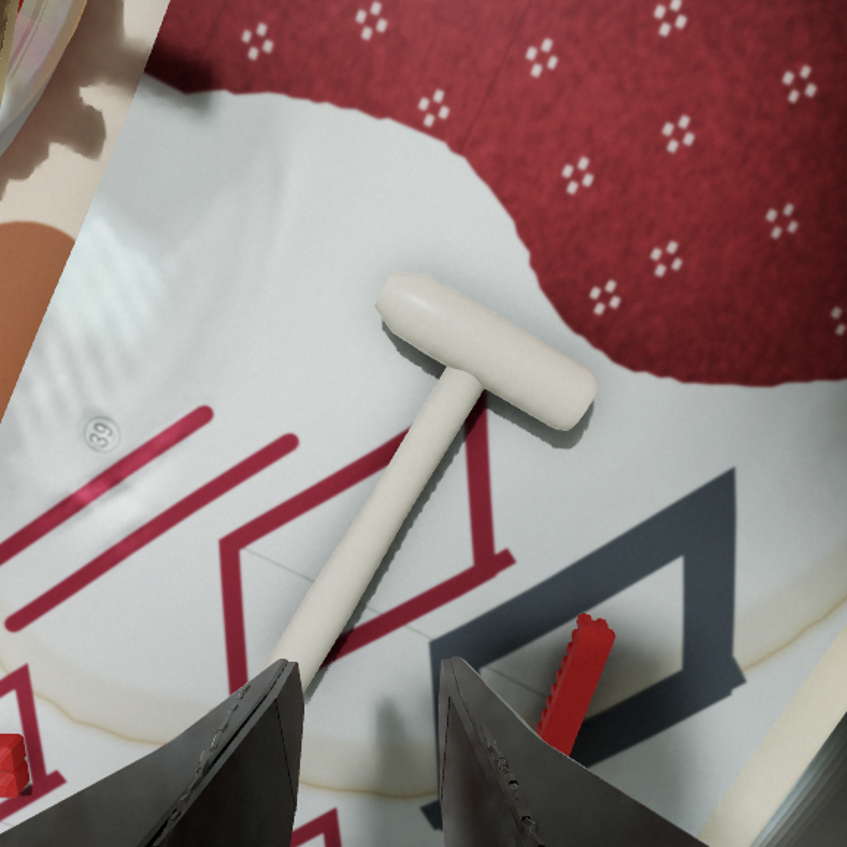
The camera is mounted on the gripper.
Prompt: How far do I shift left or right to line up with the white hammer at x=496, y=356? I need it in m. Use signs: + is left.
Response: -0.023

Prompt: How far is it from the fingertips to the red brick bar at x=562, y=727? I need it in m.
Response: 0.088

Prompt: What lateral offset separates the small red brick at x=8, y=760 from the gripper's fingertips? I need it in m. Use signs: + is left.
Response: 0.090

Prompt: Hey, is the spot at x=422, y=119 within 0.19 m of your fingertips right now? Write 1 for yes and 0 for no.
Response: 1

